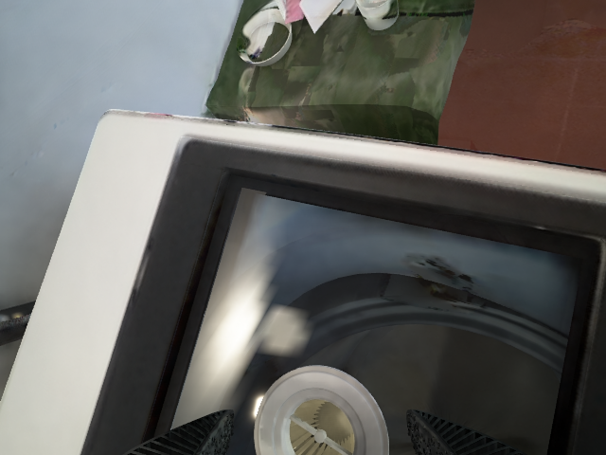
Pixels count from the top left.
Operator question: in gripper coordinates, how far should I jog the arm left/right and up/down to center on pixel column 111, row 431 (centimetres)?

Move 13.1 cm left and 5.2 cm down.

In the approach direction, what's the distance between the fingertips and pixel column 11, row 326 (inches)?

9.7 in or so.

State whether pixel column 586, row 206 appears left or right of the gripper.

Right, no doubt.

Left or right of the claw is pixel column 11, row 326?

My answer: left.

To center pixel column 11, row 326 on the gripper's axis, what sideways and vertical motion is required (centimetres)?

Move the gripper 32.6 cm left and 4.7 cm down.

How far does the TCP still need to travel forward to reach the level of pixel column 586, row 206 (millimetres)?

14 mm in the pointing direction.

